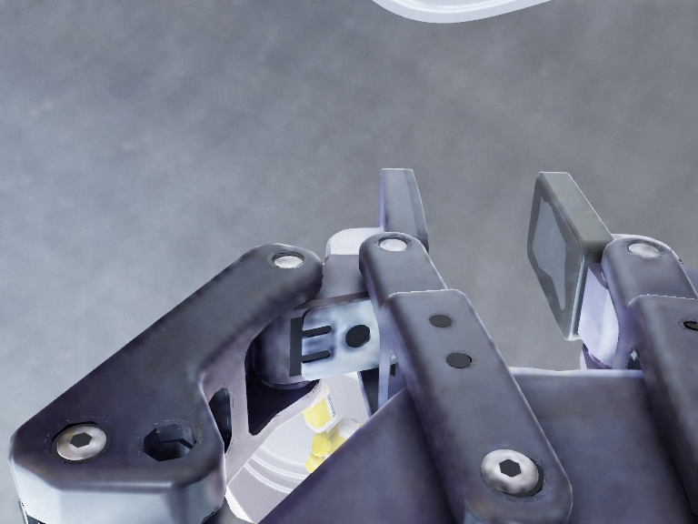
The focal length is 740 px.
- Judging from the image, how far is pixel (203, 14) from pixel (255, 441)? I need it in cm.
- 22.0 cm
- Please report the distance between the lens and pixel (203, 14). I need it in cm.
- 29.2 cm
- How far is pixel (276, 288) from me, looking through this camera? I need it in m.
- 0.112 m
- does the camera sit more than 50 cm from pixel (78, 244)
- No
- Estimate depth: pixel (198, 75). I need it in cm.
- 30.3 cm
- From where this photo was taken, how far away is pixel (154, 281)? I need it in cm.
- 34.8 cm
